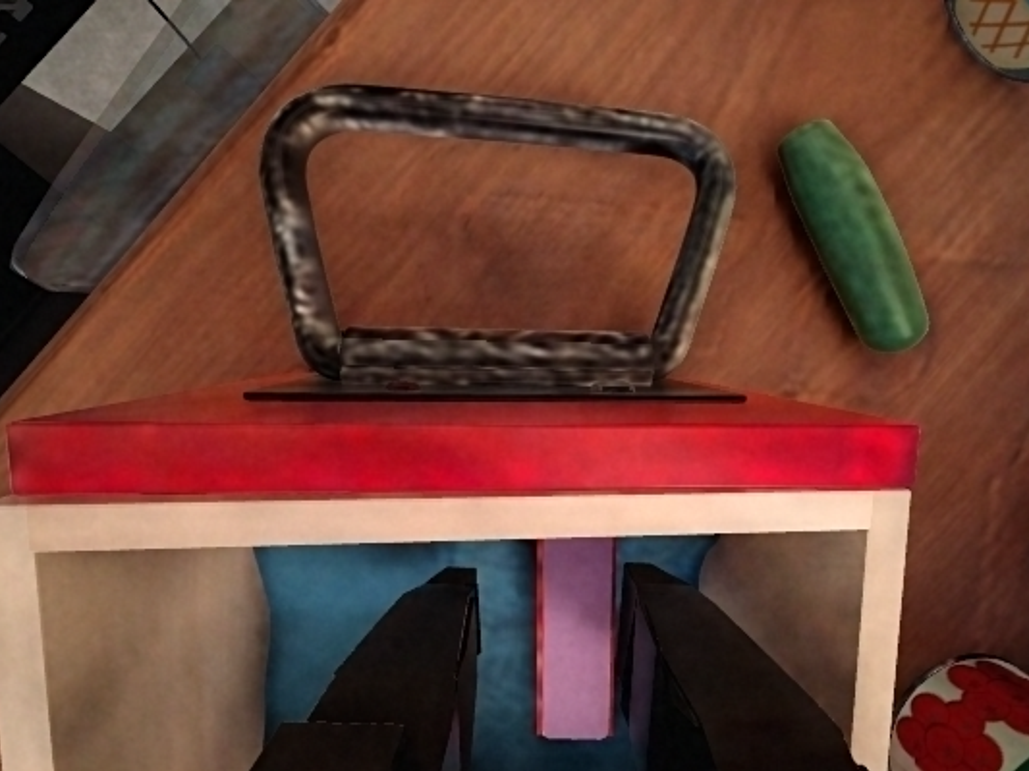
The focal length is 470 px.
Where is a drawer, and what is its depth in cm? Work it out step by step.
Position in the image: (83, 685)
Opposite edges: (5, 428), (920, 428)
Apparent span = 920 − 5 = 915 px
Real span ≈ 11.2 cm
Distance = focal length × real span / apparent span = 470 × 11.2 / 915 = 5.8 cm
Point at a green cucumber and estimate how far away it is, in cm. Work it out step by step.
Position in the image: (831, 215)
Opposite edges: (802, 125), (909, 349)
Apparent span = √((909 − 802)² + (349 − 125)²) = 248 px
Real span ≈ 7.1 cm
Distance = focal length × real span / apparent span = 470 × 7.1 / 248 = 13.5 cm
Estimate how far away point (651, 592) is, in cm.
7.7
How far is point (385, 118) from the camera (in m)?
0.099
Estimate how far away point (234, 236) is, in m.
0.130
